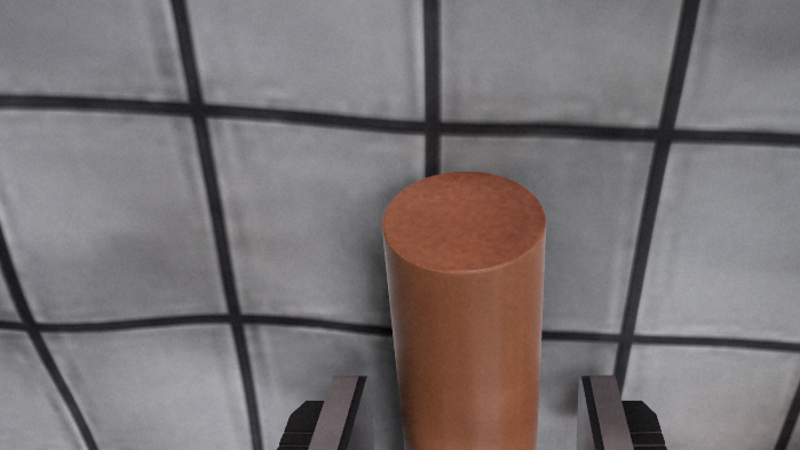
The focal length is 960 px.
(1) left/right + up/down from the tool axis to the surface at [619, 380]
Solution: For the TCP to aim directly at the surface at [619, 380], the required in-plane correction is 29 mm right and 5 mm up.
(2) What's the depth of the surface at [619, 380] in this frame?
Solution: In this image, the depth of the surface at [619, 380] is roughly 195 mm.
